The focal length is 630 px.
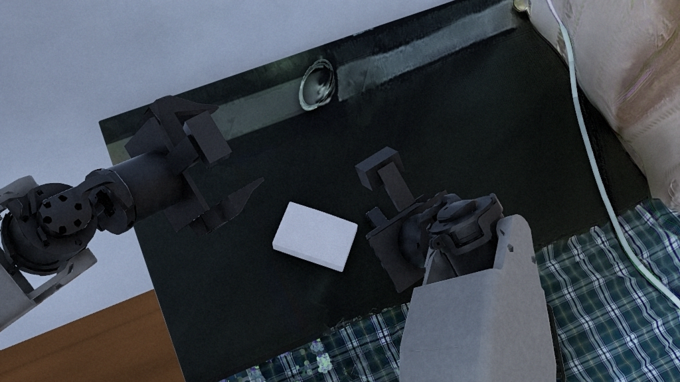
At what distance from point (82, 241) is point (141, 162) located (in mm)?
98

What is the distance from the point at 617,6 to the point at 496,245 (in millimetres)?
387

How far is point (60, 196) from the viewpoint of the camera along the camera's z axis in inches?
20.04

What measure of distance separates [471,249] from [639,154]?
0.473 meters

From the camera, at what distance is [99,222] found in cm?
58.6

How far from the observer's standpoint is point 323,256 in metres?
0.751

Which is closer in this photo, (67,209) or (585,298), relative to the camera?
(67,209)

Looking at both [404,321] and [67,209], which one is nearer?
[67,209]

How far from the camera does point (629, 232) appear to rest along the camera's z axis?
802mm

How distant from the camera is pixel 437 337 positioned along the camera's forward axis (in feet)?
1.574

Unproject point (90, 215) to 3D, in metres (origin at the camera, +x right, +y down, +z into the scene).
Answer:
(-0.205, 0.020, 0.515)

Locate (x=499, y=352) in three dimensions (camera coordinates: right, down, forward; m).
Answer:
(0.114, 0.116, 0.448)

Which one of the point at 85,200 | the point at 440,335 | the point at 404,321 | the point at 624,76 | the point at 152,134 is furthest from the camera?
the point at 624,76

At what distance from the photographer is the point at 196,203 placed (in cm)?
59.3

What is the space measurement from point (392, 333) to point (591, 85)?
1.410ft

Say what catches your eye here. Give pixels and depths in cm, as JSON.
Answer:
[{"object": "white block", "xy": [326, 238], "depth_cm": 76.1}, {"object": "white cord", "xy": [669, 294], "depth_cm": 76.2}, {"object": "coiled ring", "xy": [330, 68], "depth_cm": 88.5}]

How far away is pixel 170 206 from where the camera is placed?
24.53 inches

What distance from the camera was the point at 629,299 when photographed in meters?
0.766
